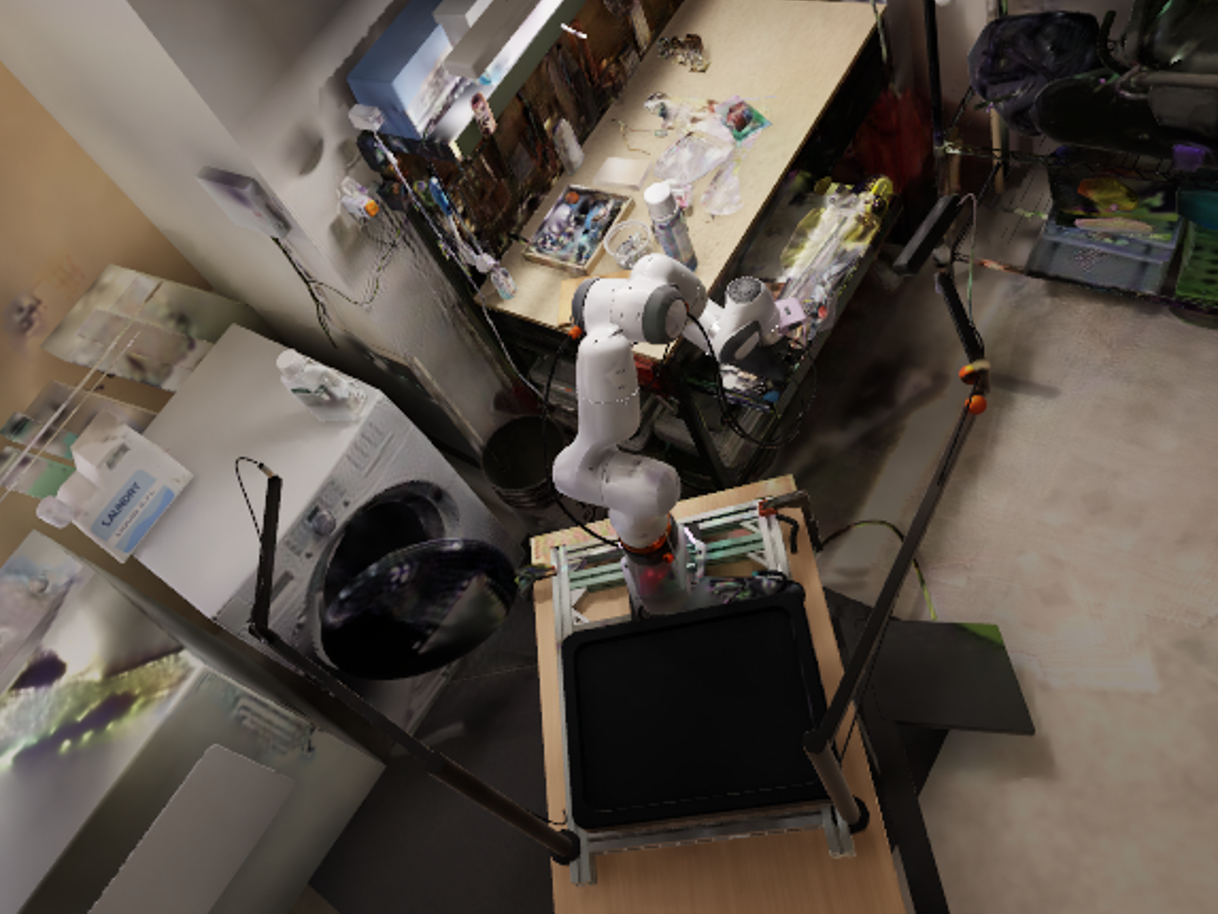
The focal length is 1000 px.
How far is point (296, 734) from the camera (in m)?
2.68
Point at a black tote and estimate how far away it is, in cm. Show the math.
Pixel: (640, 757)
Endpoints: (565, 729), (826, 697)
Apparent size = sqrt((826 - 565)^2 + (729 - 697)^2) = 263 px
True size ≈ 47.1 cm
Distance = focal length * true size / apparent size = 1000 * 47.1 / 263 = 179.1 cm
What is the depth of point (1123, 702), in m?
2.36
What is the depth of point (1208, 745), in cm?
224.8
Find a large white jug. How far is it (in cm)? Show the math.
Pixel: (100, 489)
Endpoints: (84, 531), (147, 440)
Apparent size = sqrt((147 - 84)^2 + (531 - 440)^2) = 111 px
True size ≈ 26.3 cm
Distance = focal length * true size / apparent size = 1000 * 26.3 / 111 = 236.9 cm
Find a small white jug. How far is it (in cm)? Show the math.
Pixel: (315, 385)
Endpoints: (280, 371), (365, 415)
Apparent size = sqrt((365 - 280)^2 + (415 - 371)^2) = 96 px
True size ≈ 23.8 cm
Distance = focal length * true size / apparent size = 1000 * 23.8 / 96 = 247.9 cm
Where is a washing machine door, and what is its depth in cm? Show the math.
Pixel: (417, 634)
Endpoints: (327, 654), (511, 562)
Apparent size = sqrt((511 - 327)^2 + (654 - 562)^2) = 206 px
True size ≈ 52.1 cm
Distance = focal length * true size / apparent size = 1000 * 52.1 / 206 = 252.9 cm
